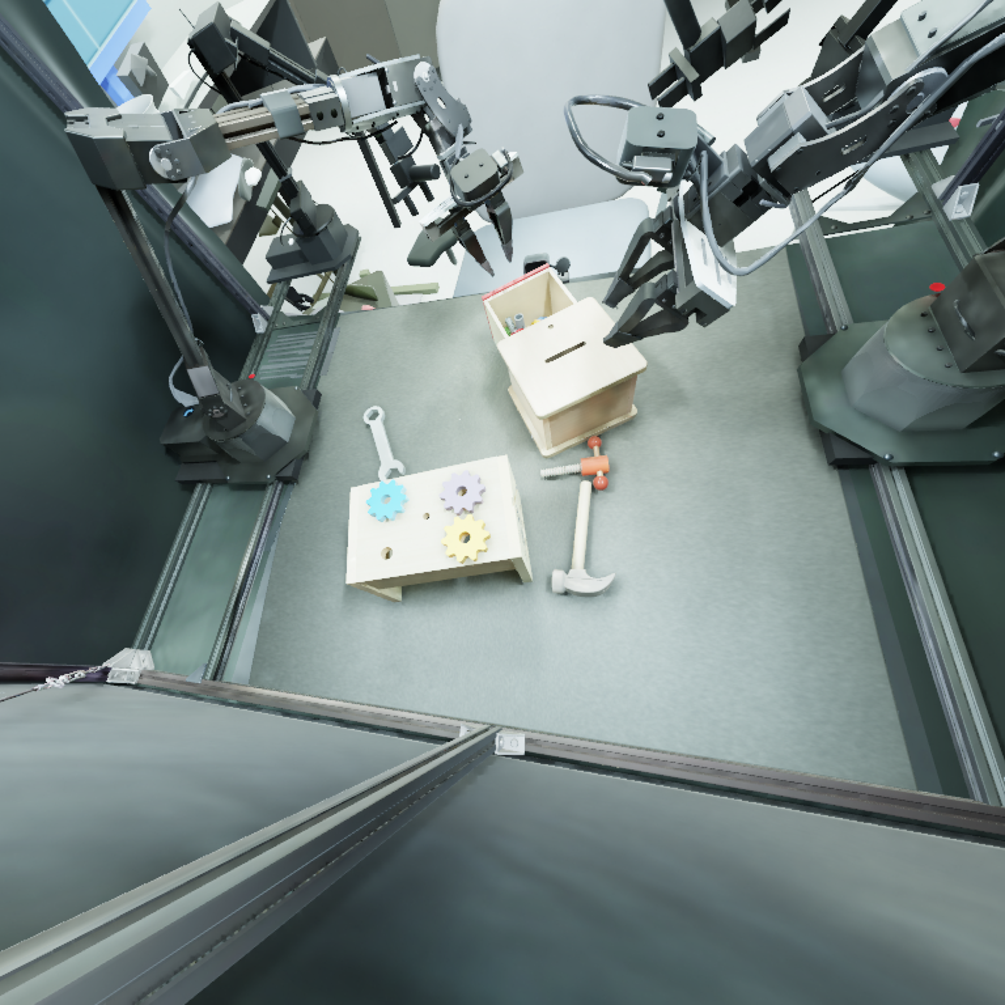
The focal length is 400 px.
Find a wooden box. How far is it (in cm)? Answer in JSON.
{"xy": [584, 397], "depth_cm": 49.4}
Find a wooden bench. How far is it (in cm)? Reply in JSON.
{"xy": [380, 550], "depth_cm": 46.5}
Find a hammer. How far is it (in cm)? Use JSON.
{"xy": [592, 585], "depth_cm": 48.0}
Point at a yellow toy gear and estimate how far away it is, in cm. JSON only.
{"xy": [454, 541], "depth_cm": 43.3}
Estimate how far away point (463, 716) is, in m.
0.488
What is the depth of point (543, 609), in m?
0.511
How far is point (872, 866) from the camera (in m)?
0.241
